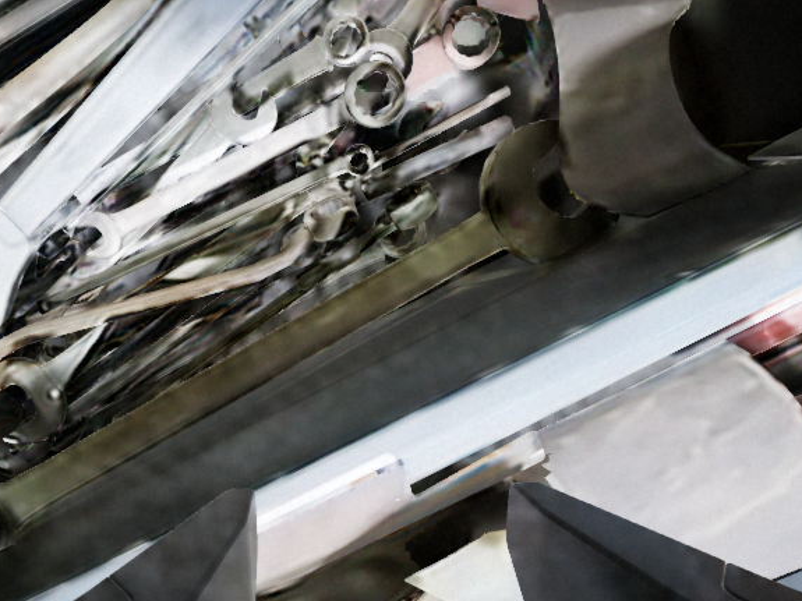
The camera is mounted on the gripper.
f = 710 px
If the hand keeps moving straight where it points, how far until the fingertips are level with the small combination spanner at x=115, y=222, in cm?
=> About 18.6 centimetres.
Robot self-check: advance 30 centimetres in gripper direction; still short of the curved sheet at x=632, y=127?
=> Nope.
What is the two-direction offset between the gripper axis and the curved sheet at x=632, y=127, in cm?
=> Right by 9.1 centimetres, then up by 6.0 centimetres.
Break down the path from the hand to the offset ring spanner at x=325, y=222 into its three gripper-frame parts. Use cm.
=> Left by 0.3 centimetres, then up by 2.9 centimetres, then forward by 17.0 centimetres.
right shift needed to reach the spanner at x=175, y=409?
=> Nope.
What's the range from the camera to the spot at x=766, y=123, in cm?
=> About 25.7 centimetres.
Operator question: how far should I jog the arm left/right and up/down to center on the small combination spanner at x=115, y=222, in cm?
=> Left by 8.4 centimetres, then up by 2.7 centimetres.
